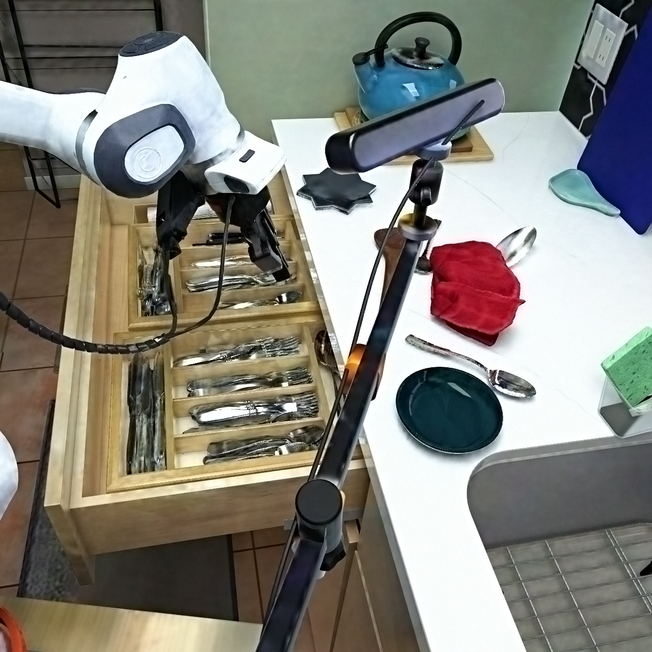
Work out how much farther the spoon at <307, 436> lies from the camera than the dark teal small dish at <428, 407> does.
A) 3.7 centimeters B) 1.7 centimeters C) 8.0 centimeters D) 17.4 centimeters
D) 17.4 centimeters
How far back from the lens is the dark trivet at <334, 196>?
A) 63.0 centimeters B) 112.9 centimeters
B) 112.9 centimeters
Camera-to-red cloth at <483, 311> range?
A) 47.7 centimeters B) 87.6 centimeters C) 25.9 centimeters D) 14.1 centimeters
B) 87.6 centimeters
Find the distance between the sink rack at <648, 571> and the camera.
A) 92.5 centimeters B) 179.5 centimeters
A) 92.5 centimeters
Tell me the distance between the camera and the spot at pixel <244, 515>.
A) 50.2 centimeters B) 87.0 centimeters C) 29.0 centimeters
B) 87.0 centimeters
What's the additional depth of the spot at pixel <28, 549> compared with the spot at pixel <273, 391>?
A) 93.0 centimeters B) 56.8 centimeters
B) 56.8 centimeters
